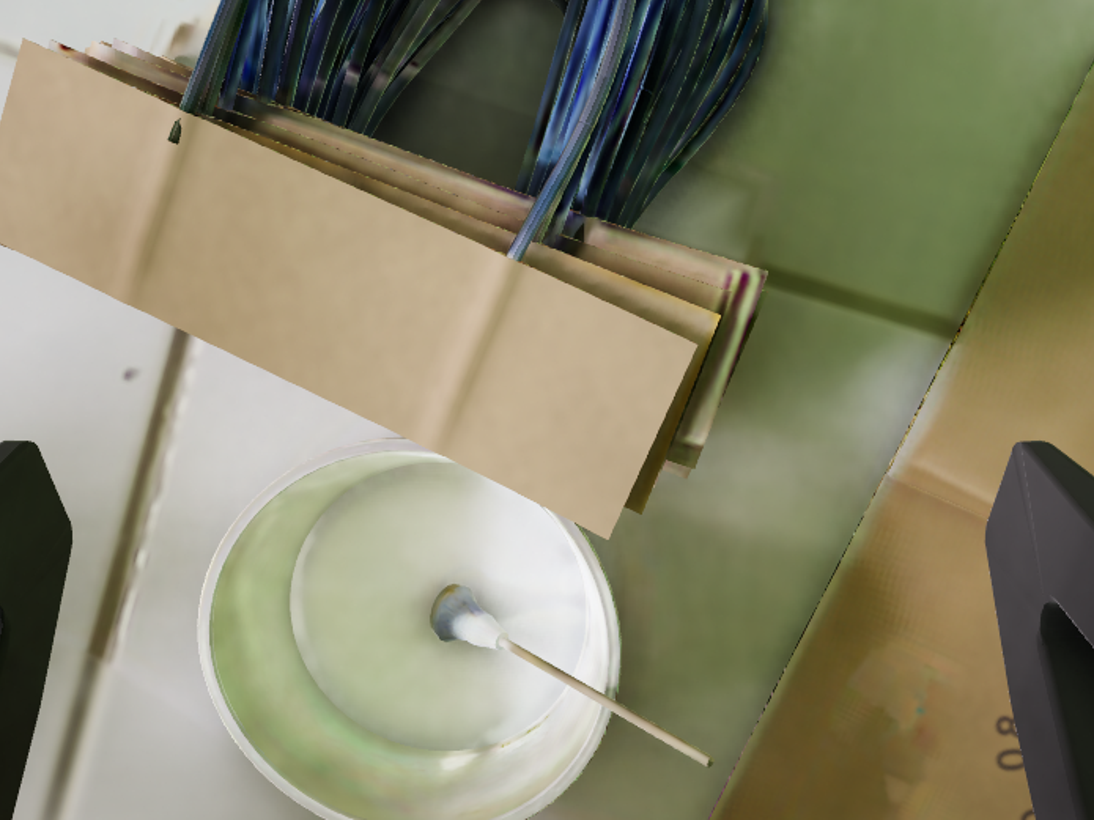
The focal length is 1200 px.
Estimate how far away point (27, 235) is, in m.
0.267
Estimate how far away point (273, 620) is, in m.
0.339
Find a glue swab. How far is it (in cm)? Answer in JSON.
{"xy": [460, 609], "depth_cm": 33.3}
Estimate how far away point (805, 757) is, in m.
0.343
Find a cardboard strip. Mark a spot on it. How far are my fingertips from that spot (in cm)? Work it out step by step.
Where the fingertips would meet: at (527, 485), depth ≈ 11.7 cm
Cardboard strip: at (287, 230), depth ≈ 25.6 cm
Forward = object depth - fingertip depth = 25.6 - 11.7 = 13.9 cm
Right of the fingertips ≈ -5.7 cm
Down from the fingertips ≈ -4.1 cm
Distance = sqrt(forward^2 + right^2 + down^2) = sqrt(13.9^2 + (-5.7)^2 + (-4.1)^2) = 15.6 cm
